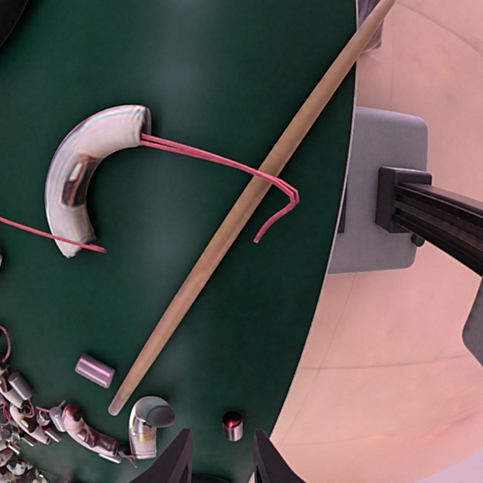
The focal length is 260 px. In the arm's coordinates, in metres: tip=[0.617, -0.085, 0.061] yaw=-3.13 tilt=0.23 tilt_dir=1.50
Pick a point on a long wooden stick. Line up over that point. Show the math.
Long wooden stick: pixel (190, 286)
Where the gripper would land: (225, 384)
Offset right in the image ≈ -0.011 m
Offset up in the image ≈ 0.059 m
Image right, in the arm's axes = (cos(yaw), sin(yaw)) = (cos(-3.13), sin(-3.13)) = (-1.000, -0.012)
Image up, in the arm's axes = (-sin(yaw), cos(yaw)) = (0.012, -1.000)
Move = offset right · image right + offset up · image up = -0.011 · (-1.000, -0.012) + 0.059 · (0.012, -1.000) = (0.012, -0.059) m
Goal = tip + move = (0.617, -0.085) + (0.012, -0.059) = (0.629, -0.144) m
Length of the move = √(0.012² + (-0.059)²) = 0.060 m
Lined up to begin with (within 0.02 m)? 0.060 ≥ 0.02, so no
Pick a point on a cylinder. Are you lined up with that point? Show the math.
Cylinder: pixel (98, 373)
Where the gripper would land: (225, 384)
Offset right in the image ≈ -0.062 m
Offset up in the image ≈ 0.010 m
Image right, in the arm's axes = (cos(yaw), sin(yaw)) = (cos(-3.13), sin(-3.13)) = (-1.000, -0.012)
Image up, in the arm's axes = (-sin(yaw), cos(yaw)) = (0.012, -1.000)
Move = offset right · image right + offset up · image up = -0.062 · (-1.000, -0.012) + 0.010 · (0.012, -1.000) = (0.062, -0.009) m
Goal = tip + move = (0.617, -0.085) + (0.062, -0.009) = (0.679, -0.094) m
Length of the move = √(0.062² + (-0.009)²) = 0.063 m
Lined up (within 0.02 m)? 0.063 ≥ 0.02, so no
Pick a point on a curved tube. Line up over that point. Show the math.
Curved tube: pixel (148, 409)
Where the gripper would land: (225, 384)
Offset right in the image ≈ -0.036 m
Offset up in the image ≈ -0.003 m
Image right, in the arm's axes = (cos(yaw), sin(yaw)) = (cos(-3.13), sin(-3.13)) = (-1.000, -0.012)
Image up, in the arm's axes = (-sin(yaw), cos(yaw)) = (0.012, -1.000)
Move = offset right · image right + offset up · image up = -0.036 · (-1.000, -0.012) + (-0.003) · (0.012, -1.000) = (0.036, 0.003) m
Goal = tip + move = (0.617, -0.085) + (0.036, 0.003) = (0.653, -0.082) m
Length of the move = √(0.036² + 0.003²) = 0.036 m
Lined up to begin with (within 0.02 m)? 0.036 ≥ 0.02, so no
